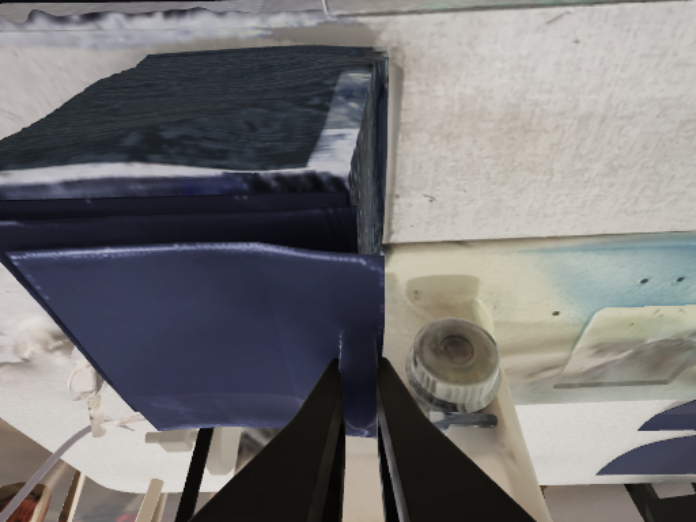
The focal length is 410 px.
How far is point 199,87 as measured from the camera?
0.12 m

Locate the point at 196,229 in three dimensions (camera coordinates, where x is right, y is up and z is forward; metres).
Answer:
(-0.034, 0.007, 0.094)

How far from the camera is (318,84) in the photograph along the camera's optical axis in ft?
0.37

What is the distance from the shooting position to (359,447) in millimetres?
179

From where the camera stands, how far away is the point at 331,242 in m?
0.10

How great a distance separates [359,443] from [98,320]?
118 millimetres

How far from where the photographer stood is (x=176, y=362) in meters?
0.13

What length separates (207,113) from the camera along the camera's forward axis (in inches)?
4.04

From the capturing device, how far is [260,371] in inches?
5.11

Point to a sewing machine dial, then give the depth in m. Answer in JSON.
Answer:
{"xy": [462, 382], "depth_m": 0.174}

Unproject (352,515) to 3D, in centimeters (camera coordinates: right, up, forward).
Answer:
(0.2, -9.9, 16.0)

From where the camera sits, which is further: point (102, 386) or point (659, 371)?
point (659, 371)

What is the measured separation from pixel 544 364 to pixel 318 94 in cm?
26.4

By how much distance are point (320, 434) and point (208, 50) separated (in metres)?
0.14

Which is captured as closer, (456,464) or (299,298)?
(456,464)

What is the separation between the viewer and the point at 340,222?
0.09 metres

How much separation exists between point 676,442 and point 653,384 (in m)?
0.15

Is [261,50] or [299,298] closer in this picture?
[299,298]
